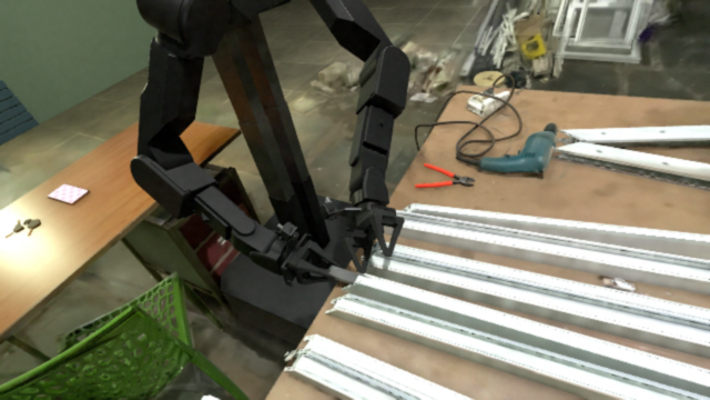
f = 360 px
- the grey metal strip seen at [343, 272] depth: 74.4 cm
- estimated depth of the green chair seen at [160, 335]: 89.0 cm
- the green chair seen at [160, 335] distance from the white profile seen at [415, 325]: 64.6 cm
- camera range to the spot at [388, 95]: 81.4 cm
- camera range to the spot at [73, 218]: 113.1 cm
